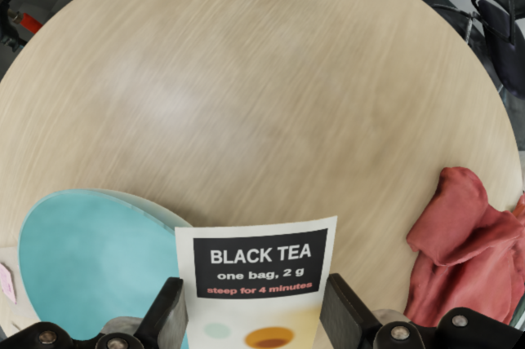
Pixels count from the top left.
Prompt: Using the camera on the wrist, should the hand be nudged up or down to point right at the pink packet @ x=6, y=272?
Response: Down

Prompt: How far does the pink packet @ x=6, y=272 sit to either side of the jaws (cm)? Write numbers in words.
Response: Thirty-one centimetres to the left

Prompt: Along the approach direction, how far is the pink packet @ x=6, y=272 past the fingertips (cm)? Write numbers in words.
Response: Eight centimetres

